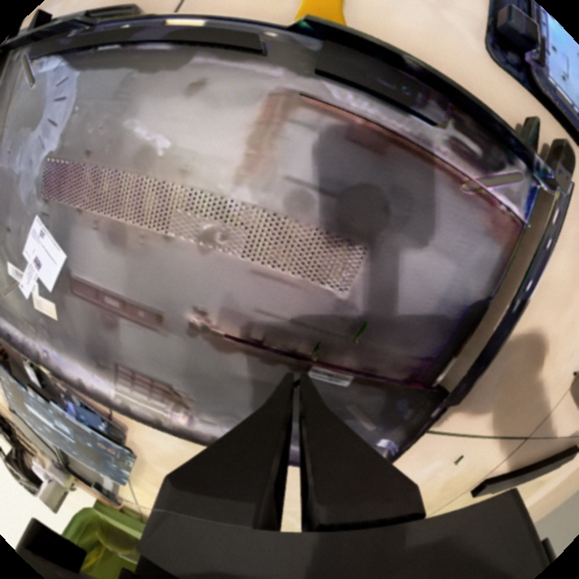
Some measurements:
(1) how far away is the white plug adapter at (63, 479) from the camera in this shot
Solution: Around 9.1 in
(2) Estimate, in the real 3D scene, the distance from the white plug adapter at (63, 479) to the blue motherboard at (32, 401).
Solution: Around 9.5 in
(3) Estimate depth: the dark grey laptop cover at (137, 105).
Solution: Around 2.9 in
(4) So how far away from us is the blue motherboard at (32, 401) in this picture?
Solution: Around 6.1 in
(5) How far do you reckon the long black bar at (493, 487) is from the dark grey laptop cover at (137, 105)?
Solution: Around 17.9 in
